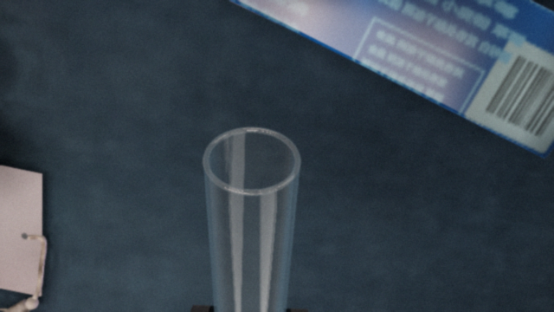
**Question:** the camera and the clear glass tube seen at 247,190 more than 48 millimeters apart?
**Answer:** yes

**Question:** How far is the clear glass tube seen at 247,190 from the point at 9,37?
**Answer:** about 184 millimeters

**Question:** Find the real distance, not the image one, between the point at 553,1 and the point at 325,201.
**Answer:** about 134 millimeters

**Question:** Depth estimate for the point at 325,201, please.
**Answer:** about 259 millimeters

